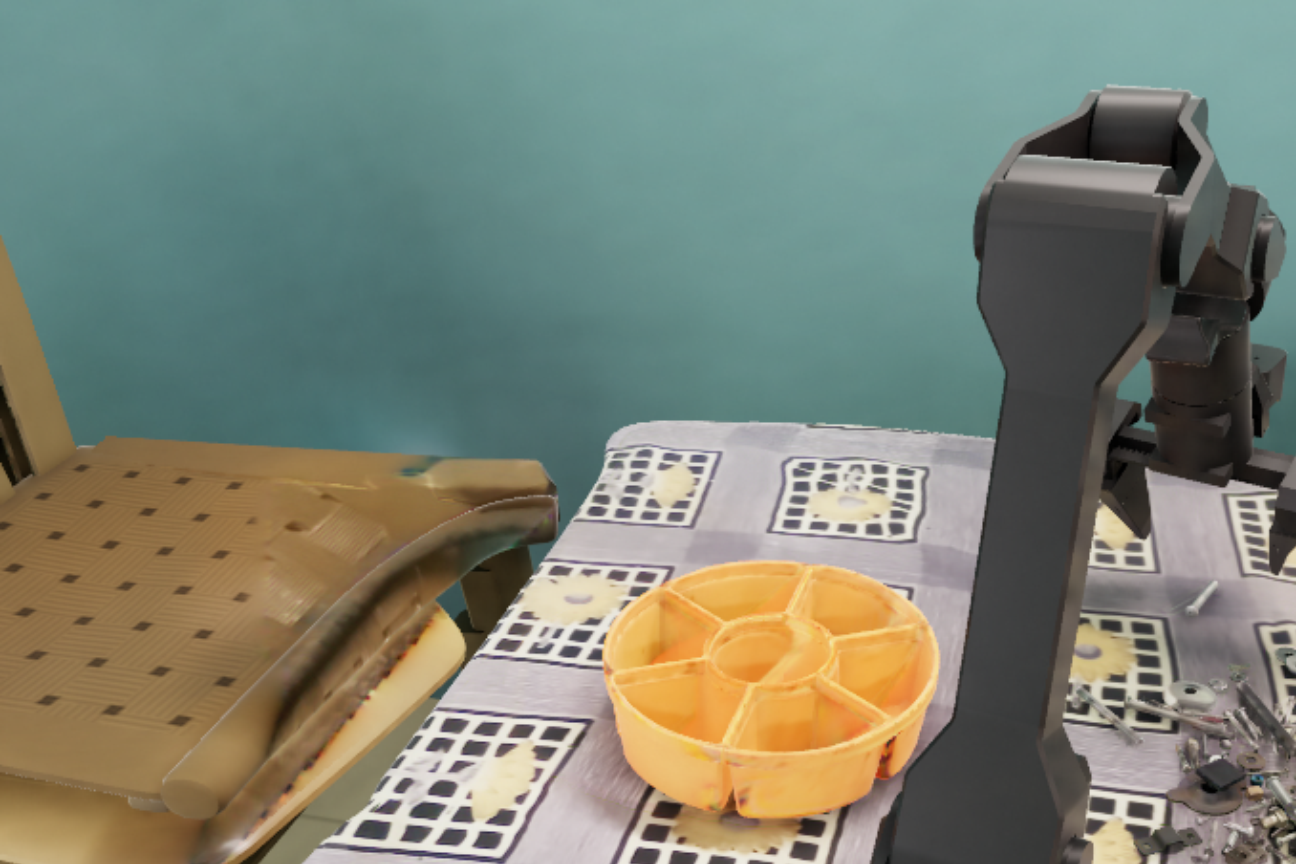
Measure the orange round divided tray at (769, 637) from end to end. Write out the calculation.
Physical span ≈ 18.8 cm
Edges: (607, 689), (936, 689)
Span in the image = 936 - 607 = 329 px
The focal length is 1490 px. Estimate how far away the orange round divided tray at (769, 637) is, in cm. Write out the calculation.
Depth = focal length · physical span / span in the image = 1490 · 18.8 / 329 = 85.1 cm
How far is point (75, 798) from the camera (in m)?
1.019
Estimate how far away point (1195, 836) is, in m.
0.805
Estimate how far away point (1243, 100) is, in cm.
138.6
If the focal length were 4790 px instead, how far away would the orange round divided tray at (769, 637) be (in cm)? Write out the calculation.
Depth = focal length · physical span / span in the image = 4790 · 18.8 / 329 = 273.7 cm
